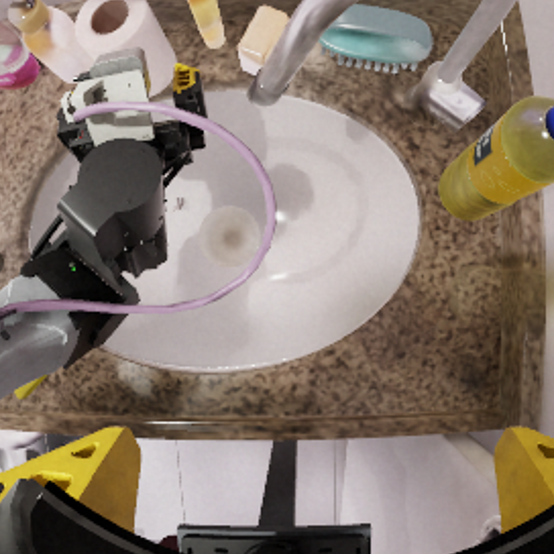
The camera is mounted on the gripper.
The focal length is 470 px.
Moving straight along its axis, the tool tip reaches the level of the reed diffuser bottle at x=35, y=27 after 347 millimetres.
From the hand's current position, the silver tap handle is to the right.
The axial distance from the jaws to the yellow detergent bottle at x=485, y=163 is 245 millimetres.
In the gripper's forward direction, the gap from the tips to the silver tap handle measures 340 millimetres.
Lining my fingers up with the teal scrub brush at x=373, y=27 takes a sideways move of 51 millimetres right.
